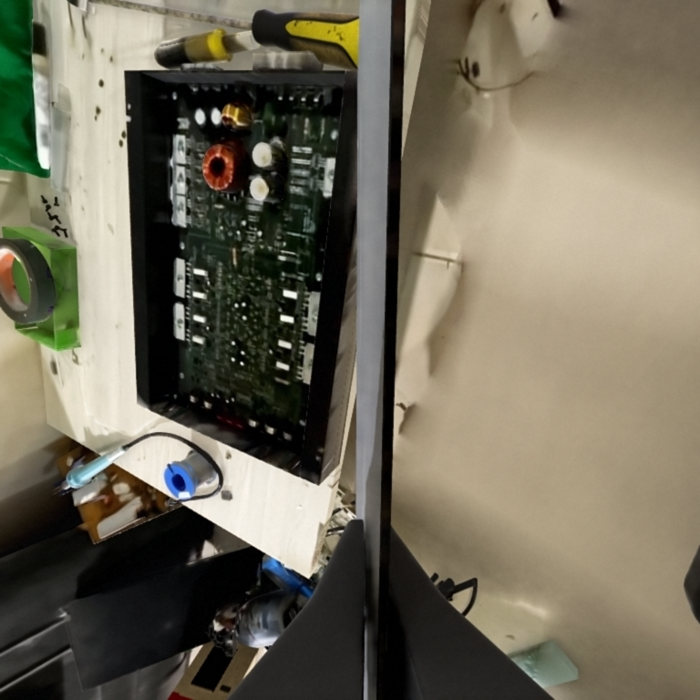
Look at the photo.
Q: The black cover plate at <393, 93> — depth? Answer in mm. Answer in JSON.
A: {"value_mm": 32}
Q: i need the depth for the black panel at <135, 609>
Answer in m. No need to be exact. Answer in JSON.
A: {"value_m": 0.69}
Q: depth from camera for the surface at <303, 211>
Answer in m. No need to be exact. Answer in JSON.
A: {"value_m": 0.35}
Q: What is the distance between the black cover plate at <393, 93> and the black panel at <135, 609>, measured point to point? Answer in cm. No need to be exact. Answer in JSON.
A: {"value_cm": 88}
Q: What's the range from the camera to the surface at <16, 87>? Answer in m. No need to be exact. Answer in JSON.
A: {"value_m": 0.46}
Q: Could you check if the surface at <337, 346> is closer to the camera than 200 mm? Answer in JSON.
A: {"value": false}
